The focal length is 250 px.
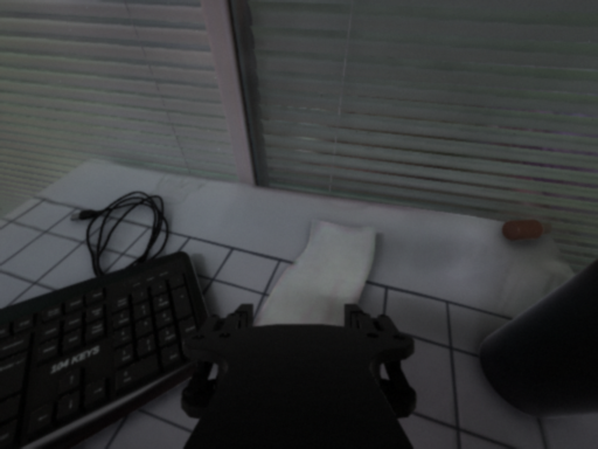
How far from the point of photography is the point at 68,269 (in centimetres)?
32.2

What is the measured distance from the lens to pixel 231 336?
100 millimetres

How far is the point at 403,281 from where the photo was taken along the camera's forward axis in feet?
1.022

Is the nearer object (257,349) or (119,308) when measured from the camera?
(257,349)

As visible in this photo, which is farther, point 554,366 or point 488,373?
point 488,373

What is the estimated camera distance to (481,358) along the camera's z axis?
0.795 ft

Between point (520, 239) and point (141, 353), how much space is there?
1.566 ft

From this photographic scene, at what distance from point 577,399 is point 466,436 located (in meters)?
0.087

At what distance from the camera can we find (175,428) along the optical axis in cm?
21.4

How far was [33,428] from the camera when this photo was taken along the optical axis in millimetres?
198

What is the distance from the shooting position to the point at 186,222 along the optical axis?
37.9 cm

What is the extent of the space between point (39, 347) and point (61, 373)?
0.131 feet

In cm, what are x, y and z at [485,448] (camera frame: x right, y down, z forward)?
(15.4, 18.5, 20.6)

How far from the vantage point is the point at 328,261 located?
0.318m

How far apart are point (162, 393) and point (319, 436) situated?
0.803 ft

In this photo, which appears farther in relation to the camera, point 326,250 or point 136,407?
point 326,250

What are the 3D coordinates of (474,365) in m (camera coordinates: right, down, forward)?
(0.175, 0.140, 0.247)
